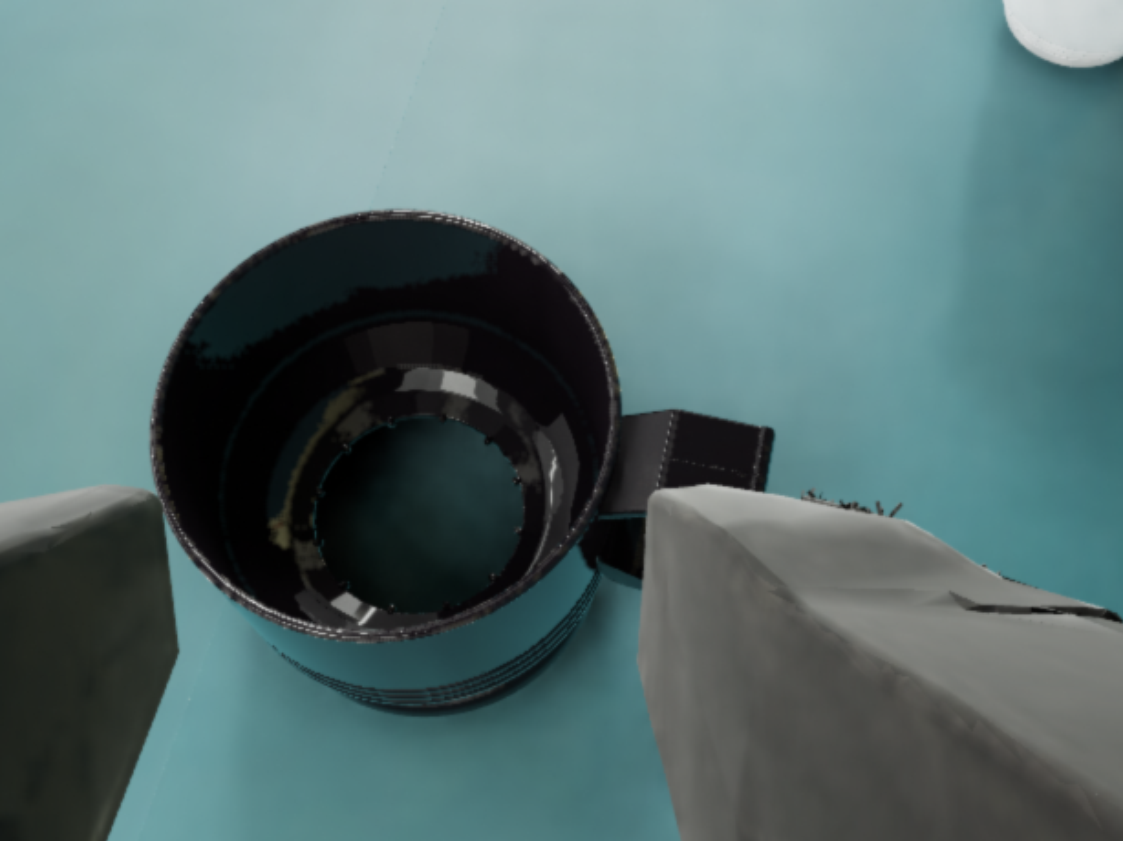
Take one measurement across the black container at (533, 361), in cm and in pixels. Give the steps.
True span ≈ 8.0 cm
Edge pixels: (203, 299), (594, 593)
Apparent span = √((594 − 203)² + (593 − 299)²) = 489 px
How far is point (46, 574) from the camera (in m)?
0.06
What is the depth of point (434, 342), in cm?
25.8
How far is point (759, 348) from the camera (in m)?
0.28
